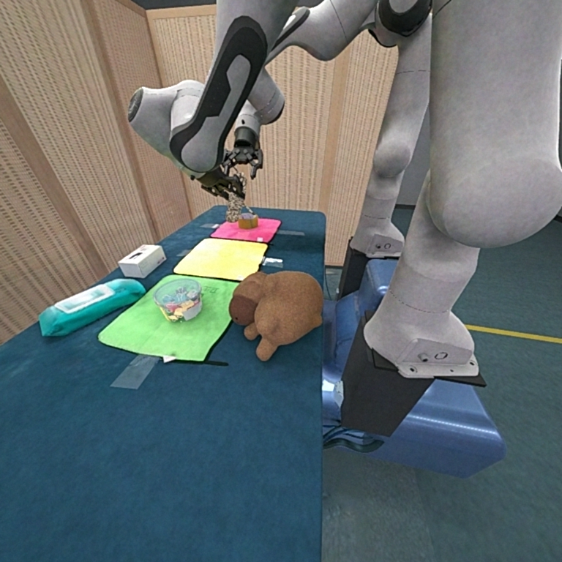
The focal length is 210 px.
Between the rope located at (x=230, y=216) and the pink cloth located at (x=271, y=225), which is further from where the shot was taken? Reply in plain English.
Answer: The pink cloth is farther.
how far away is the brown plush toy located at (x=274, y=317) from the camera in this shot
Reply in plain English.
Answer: I'd estimate 402 mm.
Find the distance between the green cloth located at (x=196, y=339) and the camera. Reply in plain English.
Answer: 487 mm or so.
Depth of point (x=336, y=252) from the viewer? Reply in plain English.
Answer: Approximately 2046 mm.
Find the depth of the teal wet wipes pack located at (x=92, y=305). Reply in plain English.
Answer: About 528 mm.
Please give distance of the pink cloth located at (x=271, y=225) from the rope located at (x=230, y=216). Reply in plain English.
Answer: Estimated: 416 mm.
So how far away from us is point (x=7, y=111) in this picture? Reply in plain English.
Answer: The camera is 692 mm from point (x=7, y=111).
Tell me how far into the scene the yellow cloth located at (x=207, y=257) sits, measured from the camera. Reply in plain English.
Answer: Looks like 803 mm.
